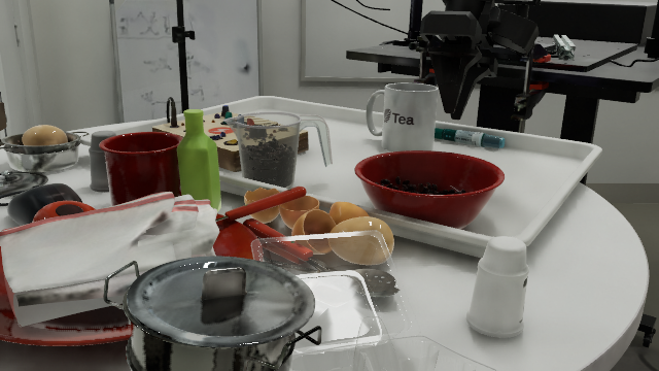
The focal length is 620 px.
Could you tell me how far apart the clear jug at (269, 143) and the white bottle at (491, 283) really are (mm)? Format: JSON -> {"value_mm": 358}
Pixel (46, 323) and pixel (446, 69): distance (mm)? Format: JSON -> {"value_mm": 501}
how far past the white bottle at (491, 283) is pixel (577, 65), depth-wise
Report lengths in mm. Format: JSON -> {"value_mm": 590}
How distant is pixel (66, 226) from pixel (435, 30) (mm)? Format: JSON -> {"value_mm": 427}
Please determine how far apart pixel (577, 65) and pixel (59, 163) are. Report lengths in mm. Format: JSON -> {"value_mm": 844}
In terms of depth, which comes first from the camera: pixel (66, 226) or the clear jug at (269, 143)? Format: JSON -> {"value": "pixel (66, 226)"}
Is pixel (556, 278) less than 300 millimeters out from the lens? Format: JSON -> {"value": false}
